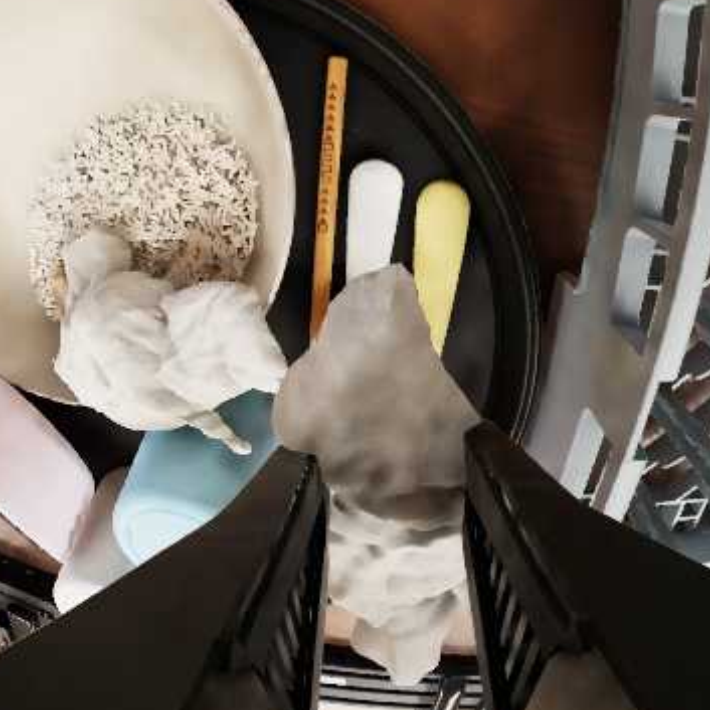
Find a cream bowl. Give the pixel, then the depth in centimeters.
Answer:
(9, 41), 19.4 centimeters

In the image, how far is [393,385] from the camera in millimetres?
80

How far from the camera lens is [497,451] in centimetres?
8.1

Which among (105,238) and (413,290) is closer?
(413,290)

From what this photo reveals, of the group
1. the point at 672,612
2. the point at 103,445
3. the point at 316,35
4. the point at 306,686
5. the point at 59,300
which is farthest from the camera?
the point at 103,445

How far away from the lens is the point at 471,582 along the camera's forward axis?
0.088 meters

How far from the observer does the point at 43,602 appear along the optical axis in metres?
0.350

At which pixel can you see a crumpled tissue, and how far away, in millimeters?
(373,342), 78 millimeters

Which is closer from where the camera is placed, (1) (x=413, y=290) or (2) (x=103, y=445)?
(1) (x=413, y=290)

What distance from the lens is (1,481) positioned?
8.39 inches

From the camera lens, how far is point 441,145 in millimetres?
223

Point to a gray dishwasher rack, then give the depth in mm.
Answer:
(600, 385), 199 mm

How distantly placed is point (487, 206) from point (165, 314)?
13.4cm

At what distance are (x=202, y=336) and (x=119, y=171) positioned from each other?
8.0 centimetres

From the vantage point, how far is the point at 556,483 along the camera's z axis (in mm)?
68

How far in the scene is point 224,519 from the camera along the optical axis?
65 millimetres

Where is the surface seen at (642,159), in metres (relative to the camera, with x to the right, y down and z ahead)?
(0.098, -0.061, 0.170)

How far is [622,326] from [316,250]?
127 mm

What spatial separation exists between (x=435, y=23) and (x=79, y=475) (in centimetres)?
25.9

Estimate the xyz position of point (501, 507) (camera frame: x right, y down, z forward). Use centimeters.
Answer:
(1.7, 1.9, 6.7)
